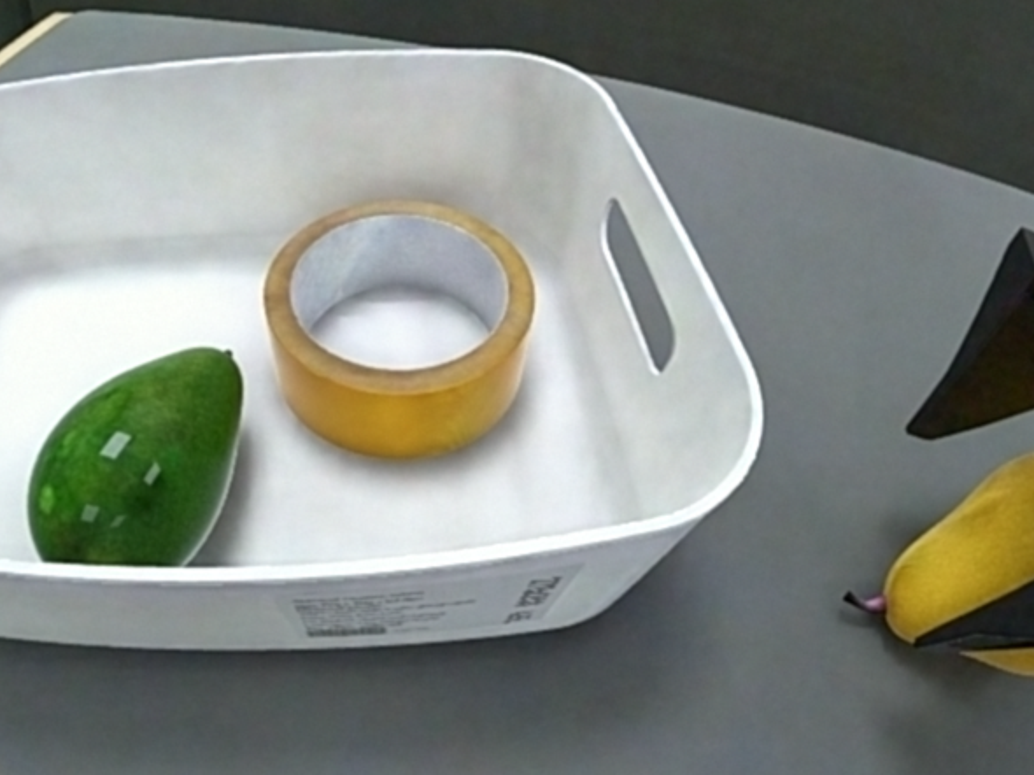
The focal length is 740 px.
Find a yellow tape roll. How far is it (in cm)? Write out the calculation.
Position in the image: (316, 398)
Edges: (268, 330), (530, 330)
Span in the image = 530 − 268 = 262 px
Real span ≈ 8.7 cm
Depth = focal length × real span / span in the image = 740 × 8.7 / 262 = 24.6 cm
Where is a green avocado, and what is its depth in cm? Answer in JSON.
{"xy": [125, 495], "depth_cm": 18.1}
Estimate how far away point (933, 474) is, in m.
0.243
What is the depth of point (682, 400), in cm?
19.7
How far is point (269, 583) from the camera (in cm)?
12.9
